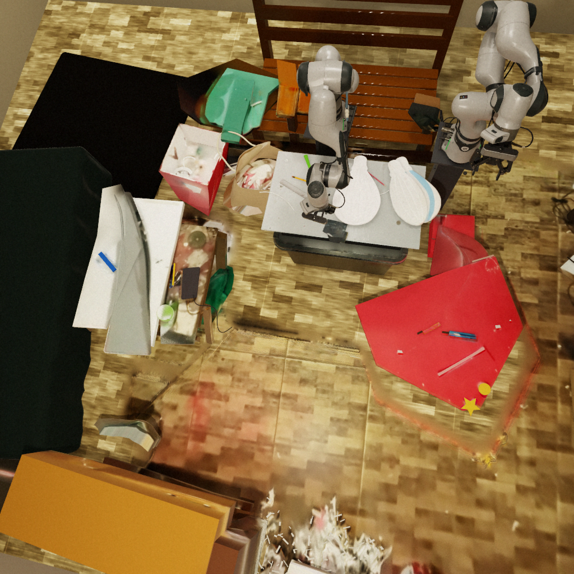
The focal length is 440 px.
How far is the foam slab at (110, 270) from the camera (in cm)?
234.9
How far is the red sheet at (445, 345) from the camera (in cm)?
240.8
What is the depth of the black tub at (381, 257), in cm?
227.7
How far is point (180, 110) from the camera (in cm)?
314.6
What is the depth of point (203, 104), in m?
2.748
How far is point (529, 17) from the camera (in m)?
1.608
